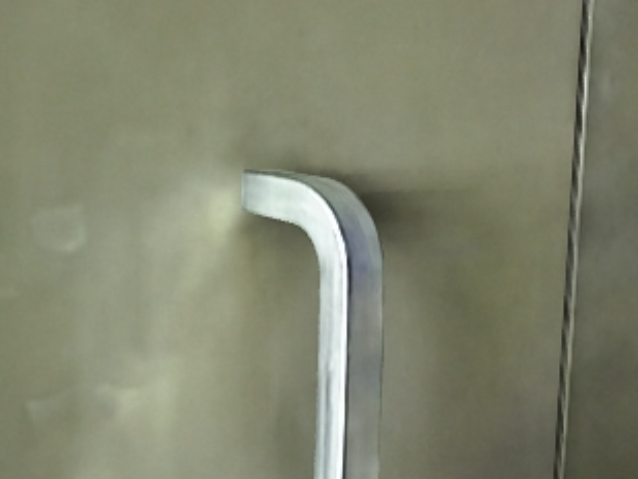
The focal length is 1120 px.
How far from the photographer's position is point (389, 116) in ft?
0.749

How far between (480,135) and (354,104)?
0.037 m

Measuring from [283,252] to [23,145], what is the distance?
0.056m

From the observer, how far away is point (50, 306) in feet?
0.609

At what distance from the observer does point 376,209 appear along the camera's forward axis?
22.9cm

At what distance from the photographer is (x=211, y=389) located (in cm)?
20.8

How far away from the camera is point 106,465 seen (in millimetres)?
195

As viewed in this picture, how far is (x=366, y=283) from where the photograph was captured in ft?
0.615

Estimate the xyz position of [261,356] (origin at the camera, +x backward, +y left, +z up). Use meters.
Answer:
(-0.214, 0.011, -0.022)

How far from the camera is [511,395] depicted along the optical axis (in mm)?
261

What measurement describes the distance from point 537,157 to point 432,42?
4.3cm

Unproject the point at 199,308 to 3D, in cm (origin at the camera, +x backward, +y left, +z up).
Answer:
(-20.4, 2.2, -1.3)

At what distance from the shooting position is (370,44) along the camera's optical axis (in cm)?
22.3

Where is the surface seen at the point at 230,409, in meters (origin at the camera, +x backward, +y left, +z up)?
(-0.211, 0.017, -0.032)

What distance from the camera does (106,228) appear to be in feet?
0.625

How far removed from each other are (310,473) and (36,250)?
0.249 ft
